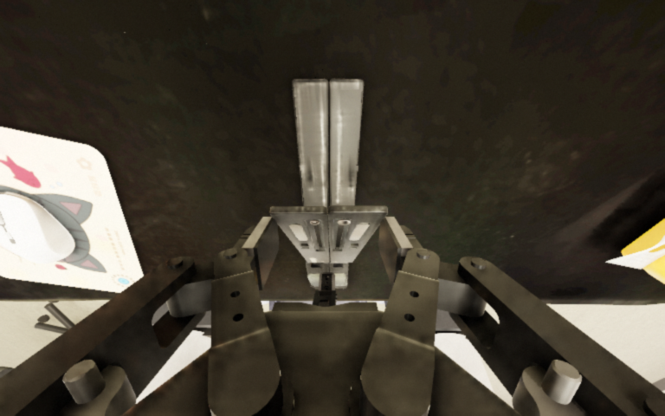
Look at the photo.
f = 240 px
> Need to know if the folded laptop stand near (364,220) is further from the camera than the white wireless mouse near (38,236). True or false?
False.
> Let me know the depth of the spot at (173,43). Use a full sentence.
The distance between the lens and the spot at (173,43) is 18.9 cm.
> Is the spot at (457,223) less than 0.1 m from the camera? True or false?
False.
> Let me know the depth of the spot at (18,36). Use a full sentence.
From the lens, the spot at (18,36) is about 18.6 cm away.
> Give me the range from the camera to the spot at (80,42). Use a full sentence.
Relative to the camera, the spot at (80,42) sits at a depth of 18.8 cm.
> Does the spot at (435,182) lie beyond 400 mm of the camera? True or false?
False.
